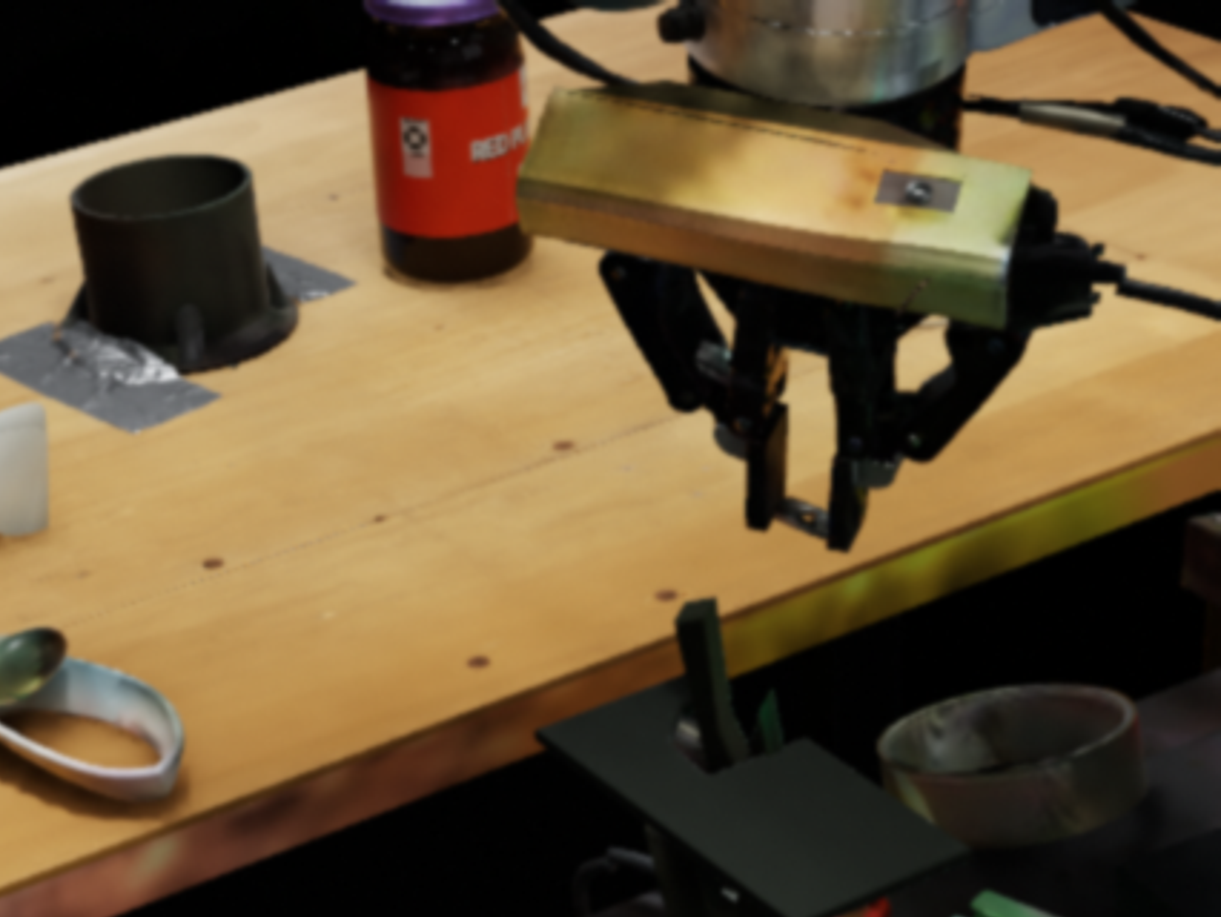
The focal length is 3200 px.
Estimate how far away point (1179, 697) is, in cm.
109.9
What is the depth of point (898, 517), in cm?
120.1
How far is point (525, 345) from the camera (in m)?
1.368
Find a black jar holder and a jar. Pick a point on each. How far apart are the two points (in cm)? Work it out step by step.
Black jar holder: at (156, 265), depth ~ 136.1 cm
Jar: at (462, 233), depth ~ 141.2 cm
Difference in the image plane ~ 13.4 cm
Depth difference = 141.2 - 136.1 = 5.1 cm
Straight-line distance = sqrt(difference in the image plane**2 + depth difference**2) = sqrt(13.4**2 + 5.1**2) = 14.3 cm
